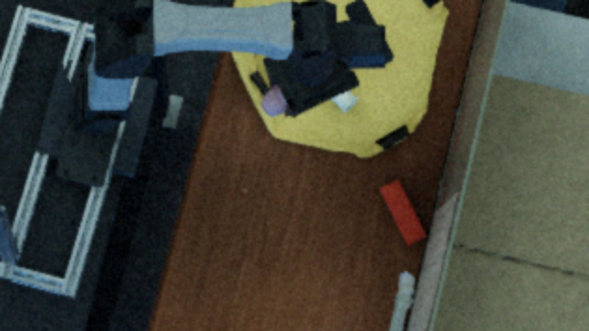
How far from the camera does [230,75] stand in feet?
15.10

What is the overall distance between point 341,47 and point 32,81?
0.57 meters

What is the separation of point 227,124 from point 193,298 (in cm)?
24.9

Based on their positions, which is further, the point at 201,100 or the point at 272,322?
the point at 201,100

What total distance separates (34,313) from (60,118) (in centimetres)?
27.5

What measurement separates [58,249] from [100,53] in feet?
1.49

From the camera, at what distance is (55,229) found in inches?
181.57

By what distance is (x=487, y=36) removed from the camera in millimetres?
4538

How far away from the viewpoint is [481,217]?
14.865ft

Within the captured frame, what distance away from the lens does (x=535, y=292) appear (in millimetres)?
4507

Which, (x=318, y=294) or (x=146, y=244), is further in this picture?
(x=146, y=244)

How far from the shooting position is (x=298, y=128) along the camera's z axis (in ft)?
15.03

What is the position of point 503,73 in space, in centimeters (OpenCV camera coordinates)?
(29.8, -13.0, 472.2)

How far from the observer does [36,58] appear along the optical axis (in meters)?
4.67

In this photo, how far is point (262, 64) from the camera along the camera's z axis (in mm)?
4603

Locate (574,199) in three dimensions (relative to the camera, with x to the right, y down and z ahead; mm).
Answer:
(383, 46, 4539)

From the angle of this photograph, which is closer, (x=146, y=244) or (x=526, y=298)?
(x=526, y=298)
